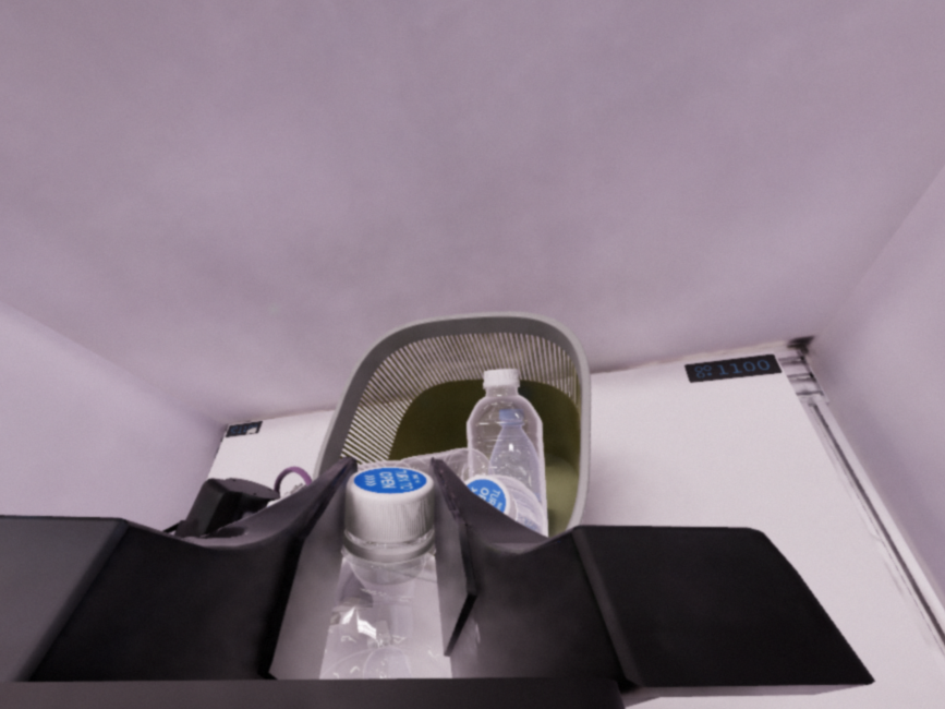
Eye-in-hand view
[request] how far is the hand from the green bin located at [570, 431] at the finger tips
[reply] 0.39 m
